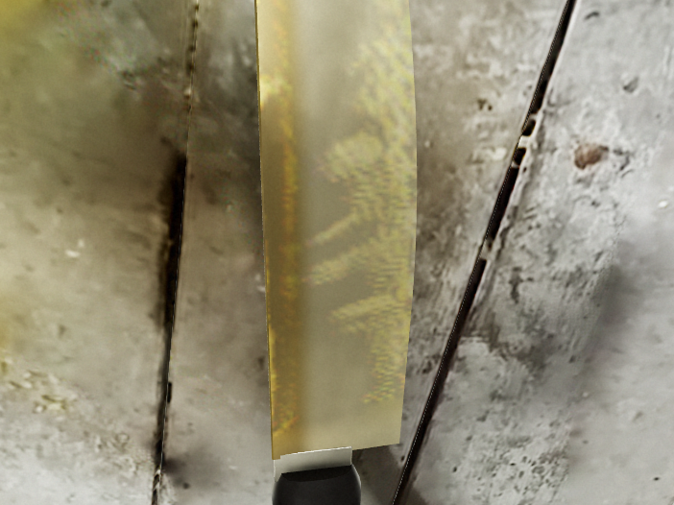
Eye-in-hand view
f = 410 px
**From the camera, how far is the kitchen knife at (334, 255) in m?**
Roughly 0.058 meters

**Given the point at (424, 354) and the point at (344, 359), return the one closer to the camera.**
The point at (344, 359)

**Looking at this photo, what's the depth of the point at (297, 130) in m?**
Roughly 0.052 meters

